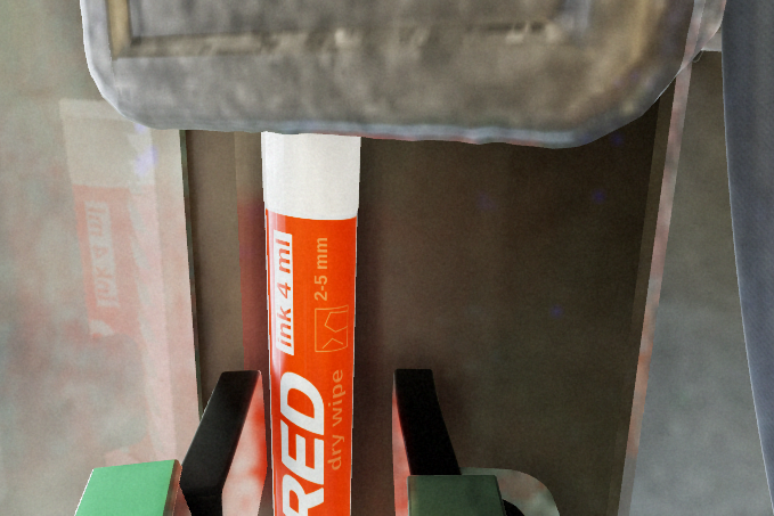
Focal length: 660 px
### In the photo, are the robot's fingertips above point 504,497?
Yes.

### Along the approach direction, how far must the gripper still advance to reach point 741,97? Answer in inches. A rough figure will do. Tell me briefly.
Around 5 inches forward.

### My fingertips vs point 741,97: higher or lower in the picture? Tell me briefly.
In the picture, the fingertips appear lower than point 741,97.

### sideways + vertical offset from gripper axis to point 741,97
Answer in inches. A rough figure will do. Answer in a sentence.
Go 6 inches right and 2 inches up.

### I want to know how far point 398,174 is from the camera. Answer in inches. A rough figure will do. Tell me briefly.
Roughly 5 inches.

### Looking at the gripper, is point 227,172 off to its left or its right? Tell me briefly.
Left, no doubt.

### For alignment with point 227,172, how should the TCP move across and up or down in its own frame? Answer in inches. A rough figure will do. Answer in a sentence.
Move 1 inch left and 2 inches up.

